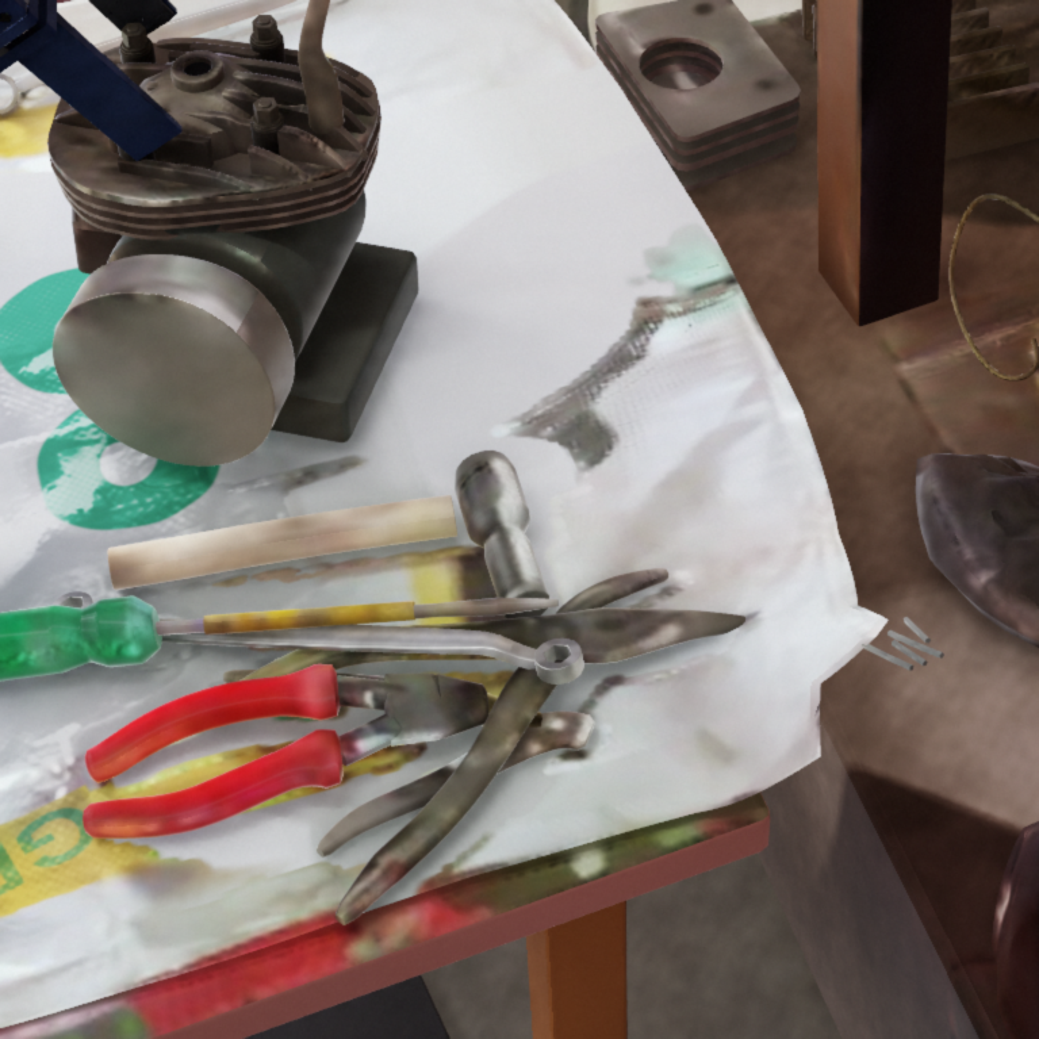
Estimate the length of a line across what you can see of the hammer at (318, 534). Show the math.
Physical span ≈ 16.0 cm
Edges: (109, 568), (454, 513)
Apparent span = √((454 - 109)² + (568 - 513)²) = 349 px
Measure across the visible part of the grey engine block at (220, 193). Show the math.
Physical span ≈ 19.2 cm
Edges: (200, 37), (253, 451)
Apparent span = √((253 - 200)² + (451 - 37)²) = 417 px
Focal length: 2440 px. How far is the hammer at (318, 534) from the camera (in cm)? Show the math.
Depth = focal length × physical span / apparent span = 2440 × 16.0 / 349 = 111.9 cm
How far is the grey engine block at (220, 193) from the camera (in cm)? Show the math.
Depth = focal length × physical span / apparent span = 2440 × 19.2 / 417 = 112.3 cm
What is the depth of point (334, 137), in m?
1.109
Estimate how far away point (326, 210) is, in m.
1.118
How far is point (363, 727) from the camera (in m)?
1.047
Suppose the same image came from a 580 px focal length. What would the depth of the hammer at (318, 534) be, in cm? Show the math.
Depth = focal length × physical span / apparent span = 580 × 16.0 / 349 = 26.6 cm
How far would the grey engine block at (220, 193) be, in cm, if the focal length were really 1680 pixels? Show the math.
Depth = focal length × physical span / apparent span = 1680 × 19.2 / 417 = 77.4 cm
